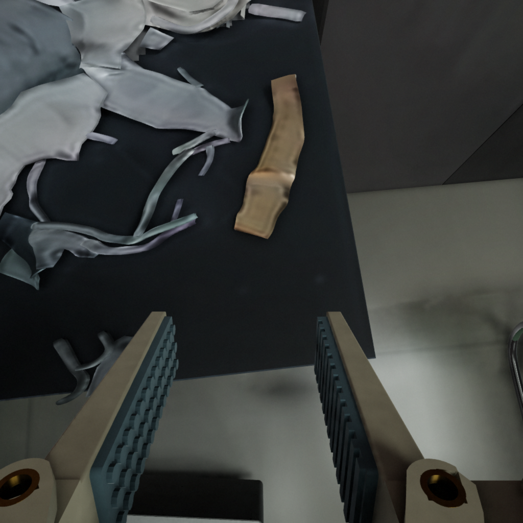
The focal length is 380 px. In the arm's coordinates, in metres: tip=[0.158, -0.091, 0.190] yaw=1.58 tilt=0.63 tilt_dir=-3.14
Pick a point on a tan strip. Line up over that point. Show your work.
Tan strip: pixel (265, 184)
Spot straight below the gripper: (254, 354)
Gap right in the image ≈ 0.008 m
Gap up in the image ≈ 0.130 m
Image right, in the arm's axes = (cos(yaw), sin(yaw)) = (cos(1.58), sin(1.58)) = (-0.009, 1.000)
Image up, in the arm's axes = (-sin(yaw), cos(yaw)) = (-1.000, -0.009)
Move = gap right × image right + gap up × image up = 0.008 × (-0.009, 1.000) + 0.130 × (-1.000, -0.009) = (-0.130, 0.007) m
Goal = tip + move = (0.158, -0.091) + (-0.130, 0.007) = (0.028, -0.084) m
Length of the move = √((-0.130)² + 0.007²) = 0.130 m
Already lined up (within 0.02 m)? 0.130 ≥ 0.02, so no
